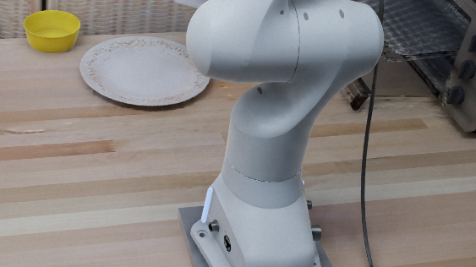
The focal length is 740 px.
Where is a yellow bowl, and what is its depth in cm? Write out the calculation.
Pixel: (51, 23)
Opposite edges: (25, 31), (78, 31)
Size in pixels = 78 - 25 = 53 px
True size: about 11.0 cm
Depth = focal length * true size / size in pixels = 740 * 11.0 / 53 = 153.6 cm
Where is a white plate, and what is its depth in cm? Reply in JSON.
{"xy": [158, 62], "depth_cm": 155.9}
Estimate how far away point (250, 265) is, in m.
1.00
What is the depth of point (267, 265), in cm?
99.3
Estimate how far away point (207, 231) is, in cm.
110.3
